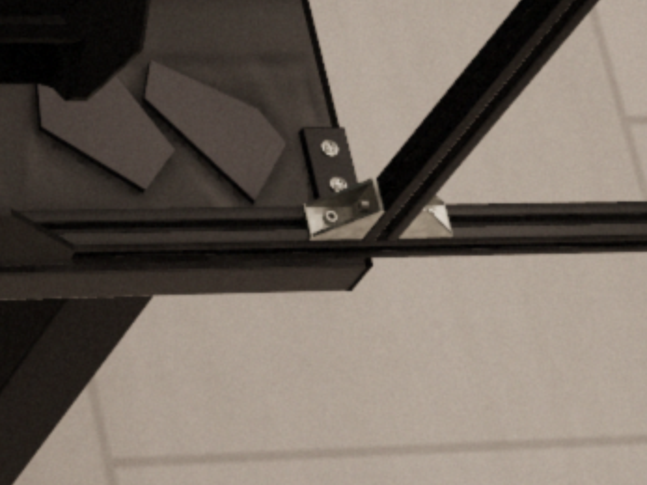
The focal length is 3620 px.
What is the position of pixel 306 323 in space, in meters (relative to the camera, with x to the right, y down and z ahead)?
(-0.012, 0.060, 2.663)

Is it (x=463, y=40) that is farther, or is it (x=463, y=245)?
(x=463, y=40)

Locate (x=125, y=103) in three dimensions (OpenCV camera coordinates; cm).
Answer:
(-9.7, -6.8, 177.3)

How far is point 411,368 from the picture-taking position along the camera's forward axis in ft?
8.793

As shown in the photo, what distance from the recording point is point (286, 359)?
264.1cm

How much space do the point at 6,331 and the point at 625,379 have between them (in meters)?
0.917

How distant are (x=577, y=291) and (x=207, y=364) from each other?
0.325 metres

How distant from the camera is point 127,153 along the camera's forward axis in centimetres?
176.0

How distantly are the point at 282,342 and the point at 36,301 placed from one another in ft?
2.524

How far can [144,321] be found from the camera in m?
2.609

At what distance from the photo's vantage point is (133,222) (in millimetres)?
1727

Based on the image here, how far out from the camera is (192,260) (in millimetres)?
1746

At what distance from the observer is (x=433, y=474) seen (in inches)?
104.04

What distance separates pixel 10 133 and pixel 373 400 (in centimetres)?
94.4

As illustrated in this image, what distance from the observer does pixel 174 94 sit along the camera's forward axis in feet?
5.864

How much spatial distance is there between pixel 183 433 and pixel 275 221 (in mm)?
834

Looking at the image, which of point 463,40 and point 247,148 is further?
point 463,40

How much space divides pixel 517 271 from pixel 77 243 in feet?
3.576

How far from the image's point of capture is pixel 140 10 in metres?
1.320

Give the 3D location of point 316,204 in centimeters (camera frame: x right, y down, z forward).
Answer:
(-0.4, -1.9, 176.1)

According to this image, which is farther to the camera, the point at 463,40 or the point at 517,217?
the point at 463,40
